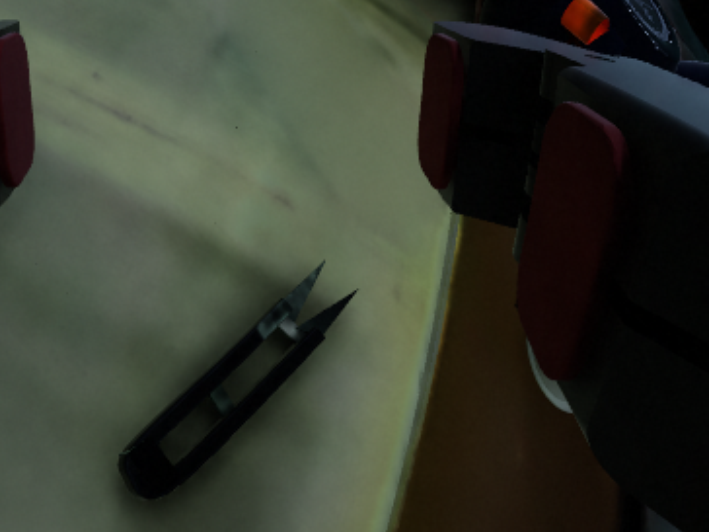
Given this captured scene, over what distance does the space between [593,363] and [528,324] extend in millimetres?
18

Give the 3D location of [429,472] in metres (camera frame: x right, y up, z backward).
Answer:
(0.032, -0.082, -0.251)

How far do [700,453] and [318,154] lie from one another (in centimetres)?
24.3

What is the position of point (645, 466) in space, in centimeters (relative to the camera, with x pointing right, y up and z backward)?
(3.5, -2.3, -6.9)

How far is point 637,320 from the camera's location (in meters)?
0.07

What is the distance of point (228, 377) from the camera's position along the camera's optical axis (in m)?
0.23

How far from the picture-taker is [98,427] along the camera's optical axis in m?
0.19

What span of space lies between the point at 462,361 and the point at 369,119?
0.13m

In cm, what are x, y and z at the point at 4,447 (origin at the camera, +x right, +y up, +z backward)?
(-10.4, -5.6, -17.0)

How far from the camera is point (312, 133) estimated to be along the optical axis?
0.957 ft

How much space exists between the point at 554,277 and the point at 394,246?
213 mm

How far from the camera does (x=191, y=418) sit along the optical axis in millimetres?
211

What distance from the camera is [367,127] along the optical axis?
31.6 centimetres

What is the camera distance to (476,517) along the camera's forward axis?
0.26 metres

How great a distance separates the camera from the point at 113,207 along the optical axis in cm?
22.0

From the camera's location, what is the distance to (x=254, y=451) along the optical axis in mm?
221
